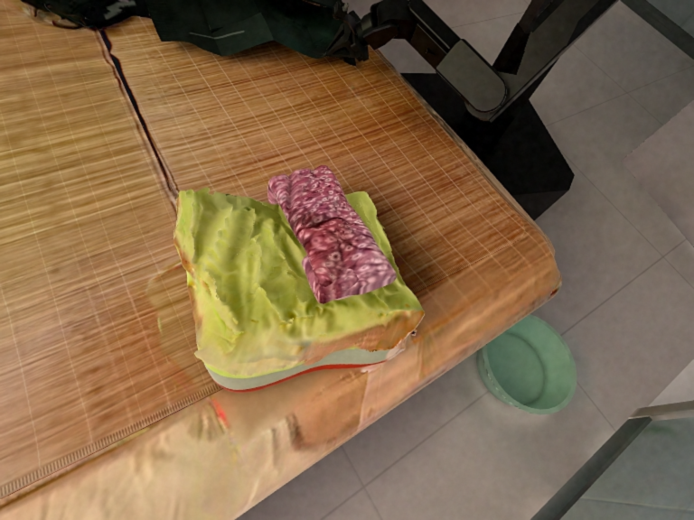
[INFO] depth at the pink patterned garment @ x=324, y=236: 60.5 cm.
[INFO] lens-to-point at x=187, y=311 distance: 66.6 cm.
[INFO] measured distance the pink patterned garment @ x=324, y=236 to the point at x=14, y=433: 51.4 cm.
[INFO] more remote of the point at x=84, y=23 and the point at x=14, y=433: The point at x=84, y=23.
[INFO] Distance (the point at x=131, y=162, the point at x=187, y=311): 34.8 cm.
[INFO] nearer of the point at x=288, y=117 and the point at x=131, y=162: The point at x=131, y=162.
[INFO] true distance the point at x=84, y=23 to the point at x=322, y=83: 57.2 cm.
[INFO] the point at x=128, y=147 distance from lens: 79.7 cm.
